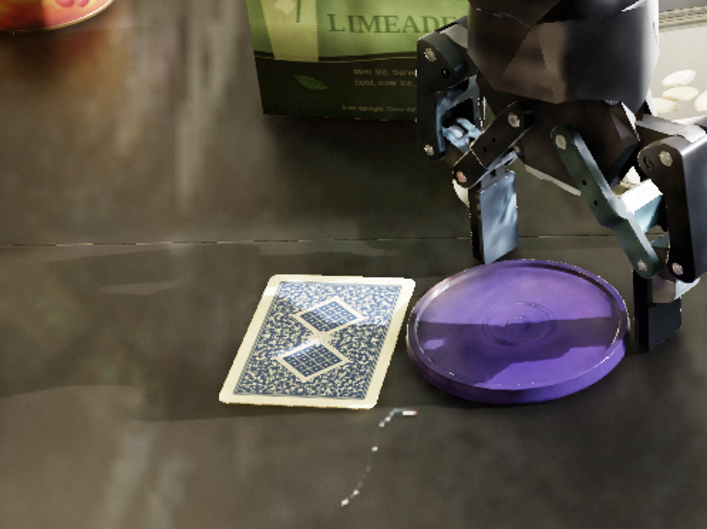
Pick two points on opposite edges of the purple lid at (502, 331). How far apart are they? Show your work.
Actual size ≈ 9.0 cm
Opposite edges: (406, 331), (630, 331)
Size in the image = 630 - 406 = 224 px
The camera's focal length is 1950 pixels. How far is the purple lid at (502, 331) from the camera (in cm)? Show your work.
Distance = focal length × actual size / size in the image = 1950 × 9.0 / 224 = 78.3 cm
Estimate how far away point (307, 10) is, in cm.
91.6
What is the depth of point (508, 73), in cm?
71.7
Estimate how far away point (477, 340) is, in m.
0.78
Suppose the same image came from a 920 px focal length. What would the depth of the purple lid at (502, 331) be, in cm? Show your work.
Distance = focal length × actual size / size in the image = 920 × 9.0 / 224 = 37.0 cm
